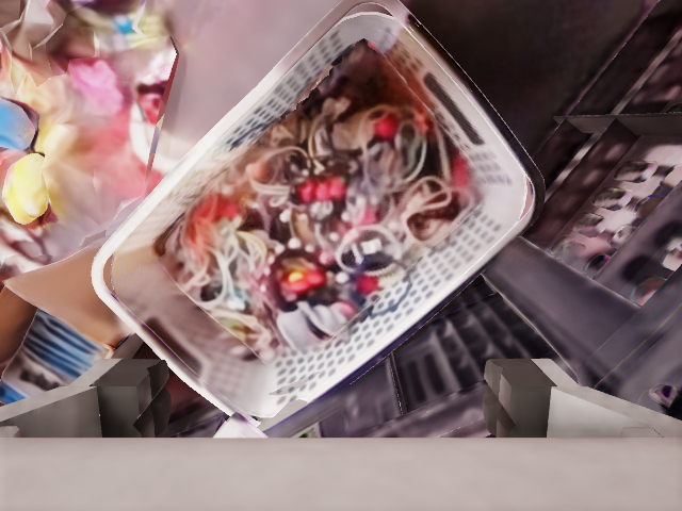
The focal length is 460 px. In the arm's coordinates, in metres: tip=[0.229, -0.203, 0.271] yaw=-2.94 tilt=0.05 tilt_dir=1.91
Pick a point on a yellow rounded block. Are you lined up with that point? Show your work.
Yellow rounded block: pixel (28, 177)
Spot straight below the gripper: (334, 213)
Error right in the picture ≈ -0.247 m
Error up in the picture ≈ 0.028 m
Picture right, in the arm's axes = (cos(yaw), sin(yaw)) = (cos(-2.94), sin(-2.94)) = (-0.980, -0.200)
Picture up, in the arm's axes = (-sin(yaw), cos(yaw)) = (0.200, -0.980)
Move = error right * picture right + error up * picture up = -0.247 * (-0.980, -0.200) + 0.028 * (0.200, -0.980) = (0.248, 0.022) m
Goal = tip + move = (0.229, -0.203) + (0.248, 0.022) = (0.477, -0.181) m
Length of the move = sqrt(0.248^2 + 0.022^2) = 0.249 m
Lined up (within 0.02 m)? 0.249 >= 0.02, so no
